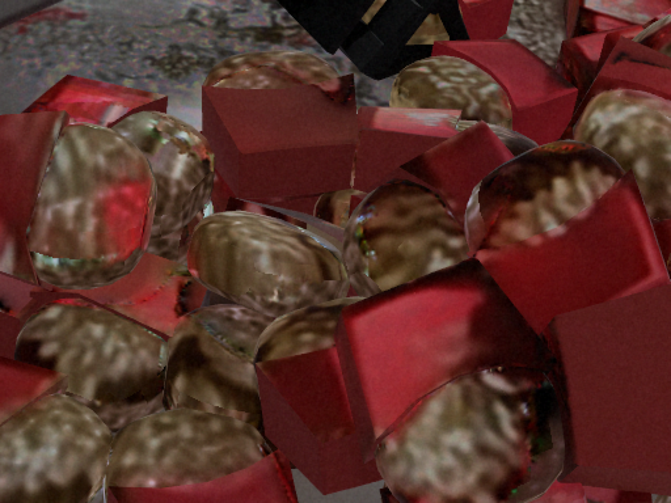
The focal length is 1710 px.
In this picture, how far from the camera is the spot at pixel <169, 222>?
Options: 1495 millimetres | 761 millimetres
761 millimetres
Find the depth of the spot at pixel <650, 3>.
Options: 1691 millimetres | 558 millimetres | 971 millimetres
971 millimetres
What's the depth to the spot at pixel <577, 434>?
Options: 161 millimetres | 313 millimetres | 609 millimetres
609 millimetres
depth from camera for the spot at pixel <502, 170>
Options: 705 millimetres | 1349 millimetres
705 millimetres
how far away is the spot at pixel <586, 49> from the camera in this shot
Options: 932 millimetres | 1471 millimetres
932 millimetres
How far into the scene is the spot at pixel <342, 198>, counting from the camera?
Options: 317 millimetres | 792 millimetres | 501 millimetres
792 millimetres
What depth does the camera see the spot at pixel <0, 360> at?
Options: 3412 millimetres | 1554 millimetres | 707 millimetres | 322 millimetres
707 millimetres
I want to know how far the spot at pixel <502, 170> is from the spot at pixel <0, 360>.
Options: 24 millimetres | 50 millimetres | 222 millimetres | 106 millimetres
222 millimetres
